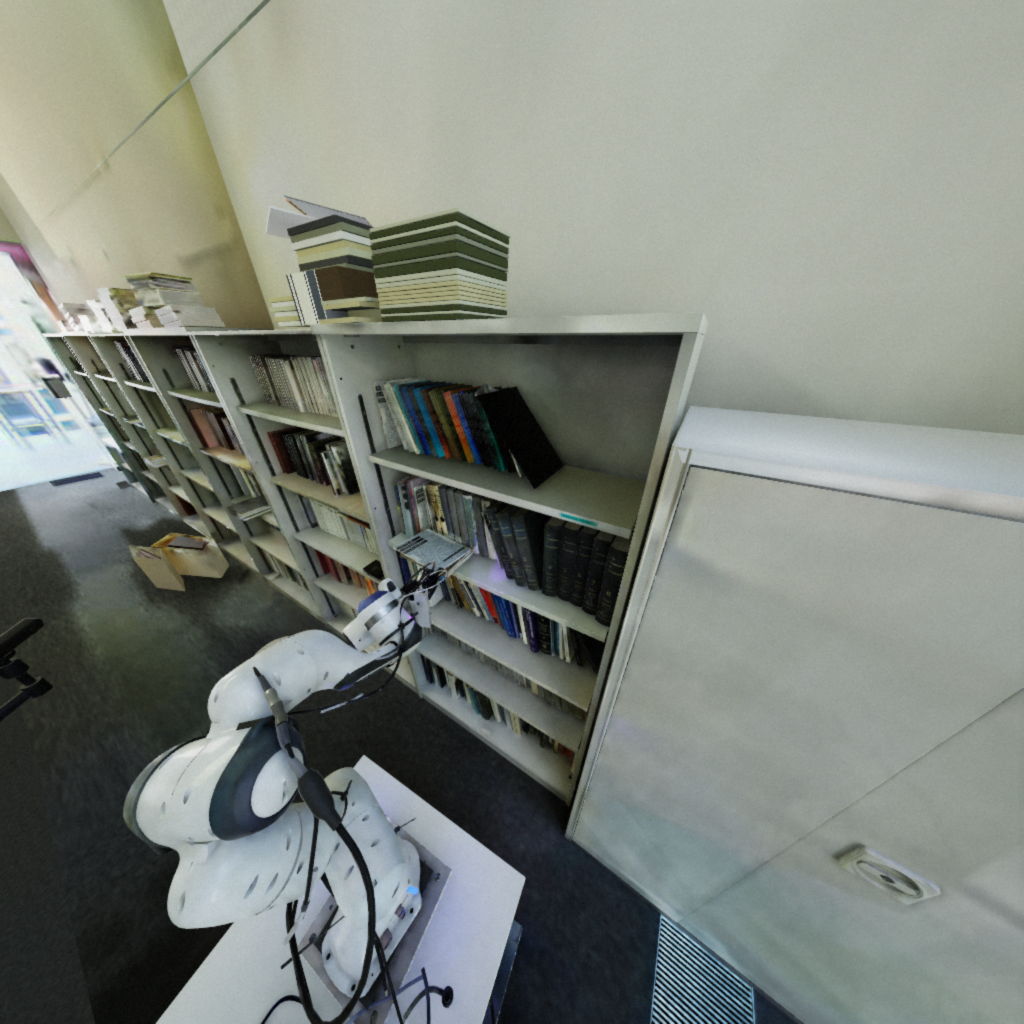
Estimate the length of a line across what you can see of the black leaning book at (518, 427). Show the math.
Actual span ≈ 32.3 cm
Edges: (492, 387), (549, 476)
Span in pixels = √((549 - 492)² + (476 - 387)²) = 106 px
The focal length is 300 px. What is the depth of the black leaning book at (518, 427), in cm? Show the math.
Distance = focal length × actual span / span in pixels = 300 × 32.3 / 106 = 91.4 cm
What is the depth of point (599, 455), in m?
0.958
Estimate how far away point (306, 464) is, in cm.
163.3
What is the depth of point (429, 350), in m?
1.120
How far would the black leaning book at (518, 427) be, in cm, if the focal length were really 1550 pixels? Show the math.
Distance = focal length × actual span / span in pixels = 1550 × 32.3 / 106 = 472.3 cm
